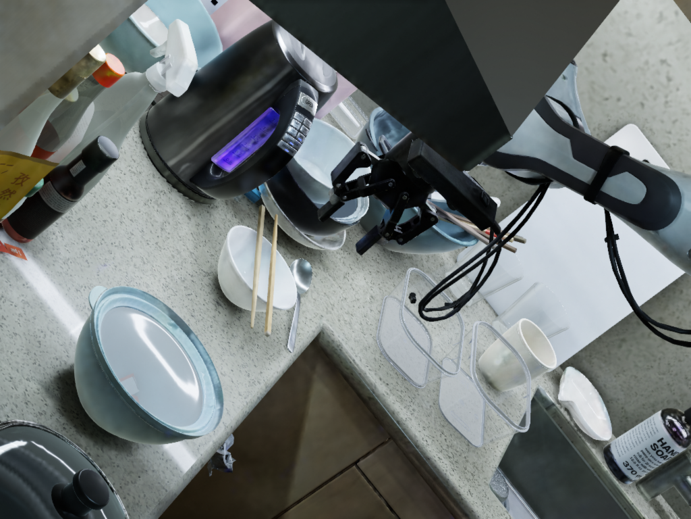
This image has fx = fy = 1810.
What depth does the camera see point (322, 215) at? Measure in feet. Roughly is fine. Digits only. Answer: 7
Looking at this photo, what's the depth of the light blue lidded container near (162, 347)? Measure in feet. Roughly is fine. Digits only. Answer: 7
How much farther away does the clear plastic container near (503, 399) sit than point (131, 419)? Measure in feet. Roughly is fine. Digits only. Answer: 3
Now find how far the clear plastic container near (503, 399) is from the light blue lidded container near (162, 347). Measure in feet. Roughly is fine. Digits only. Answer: 3
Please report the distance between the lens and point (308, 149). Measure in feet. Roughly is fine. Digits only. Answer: 9
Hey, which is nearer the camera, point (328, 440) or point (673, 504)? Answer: point (328, 440)
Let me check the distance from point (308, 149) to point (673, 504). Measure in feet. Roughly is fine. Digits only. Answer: 3
